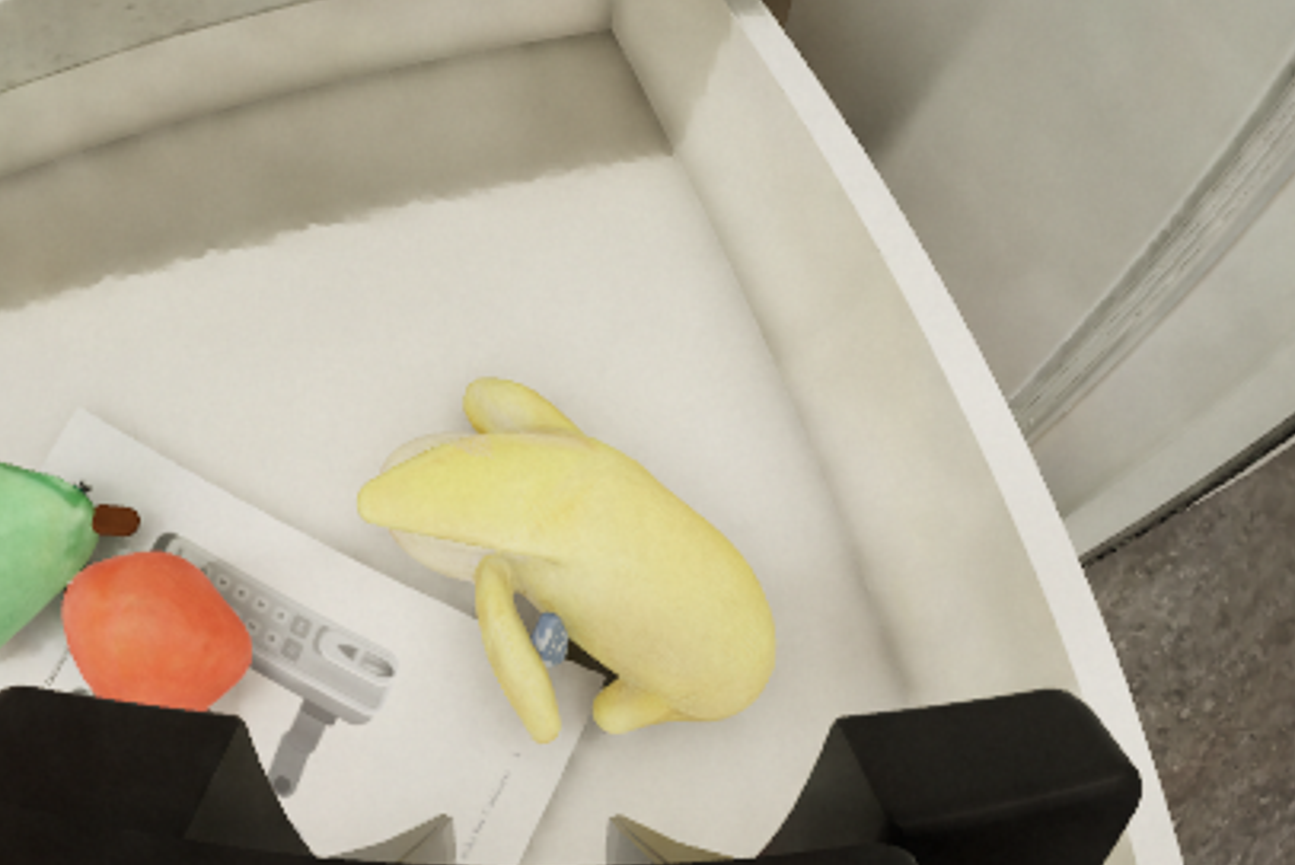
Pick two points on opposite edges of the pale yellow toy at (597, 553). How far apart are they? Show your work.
Actual size ≈ 6.5 cm
Edge pixels: (482, 644), (674, 494)
Apparent size = √((674 - 482)² + (644 - 494)²) = 244 px
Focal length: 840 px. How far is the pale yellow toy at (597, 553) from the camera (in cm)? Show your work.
Distance from the camera = focal length · actual size / apparent size = 840 · 6.5 / 244 = 22.4 cm
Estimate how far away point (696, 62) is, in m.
0.295
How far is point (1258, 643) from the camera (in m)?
0.879
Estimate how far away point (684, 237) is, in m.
0.323
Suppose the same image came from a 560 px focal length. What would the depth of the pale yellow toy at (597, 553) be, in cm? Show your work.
Distance from the camera = focal length · actual size / apparent size = 560 · 6.5 / 244 = 14.9 cm
